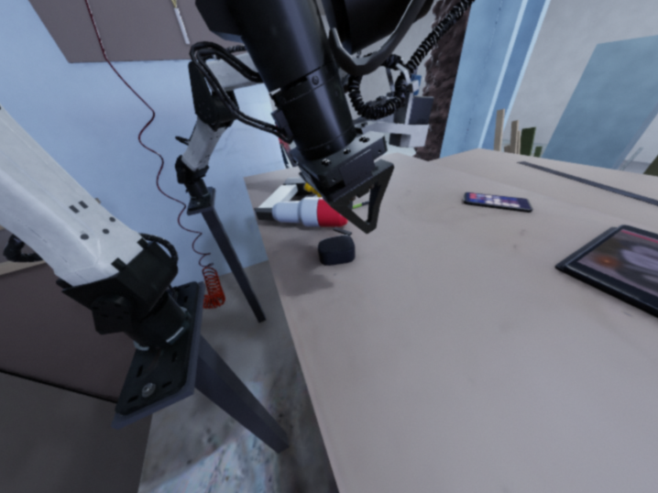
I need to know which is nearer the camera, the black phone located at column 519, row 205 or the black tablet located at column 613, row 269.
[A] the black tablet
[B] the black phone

[A] the black tablet

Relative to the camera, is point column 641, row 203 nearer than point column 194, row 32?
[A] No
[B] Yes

[B] Yes

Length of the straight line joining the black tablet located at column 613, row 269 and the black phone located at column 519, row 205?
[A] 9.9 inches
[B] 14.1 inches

[A] 9.9 inches

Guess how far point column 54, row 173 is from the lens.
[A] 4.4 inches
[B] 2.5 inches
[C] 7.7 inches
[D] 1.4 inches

[C] 7.7 inches

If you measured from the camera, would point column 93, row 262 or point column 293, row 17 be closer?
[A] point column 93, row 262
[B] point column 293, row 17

[B] point column 293, row 17

